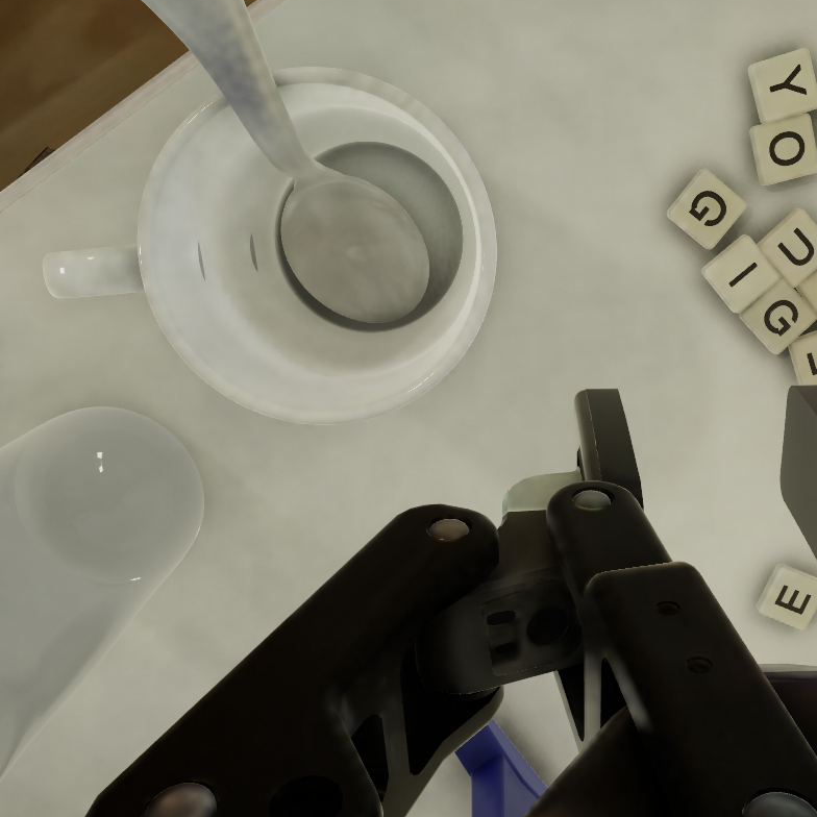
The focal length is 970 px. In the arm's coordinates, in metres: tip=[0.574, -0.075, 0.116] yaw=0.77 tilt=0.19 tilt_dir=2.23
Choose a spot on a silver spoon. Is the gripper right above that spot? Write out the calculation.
Silver spoon: pixel (376, 276)
Going straight down, the gripper lands at: (598, 318)
Error right in the image: about -0.073 m
Error up in the image: about 0.017 m
Image right, in the arm's axes = (cos(yaw), sin(yaw)) = (cos(0.77), sin(0.77)) = (0.718, 0.696)
Image up, in the arm's axes = (-sin(yaw), cos(yaw)) = (-0.696, 0.718)
Move = error right * image right + error up * image up = -0.073 * (0.718, 0.696) + 0.017 * (-0.696, 0.718) = (-0.064, -0.039) m
Target = tip + move = (0.574, -0.075) + (-0.064, -0.039) = (0.510, -0.114) m
Distance to move = sqrt((-0.064)^2 + (-0.039)^2) = 0.075 m
Lined up (within 0.02 m)? 0.075 >= 0.02, so no
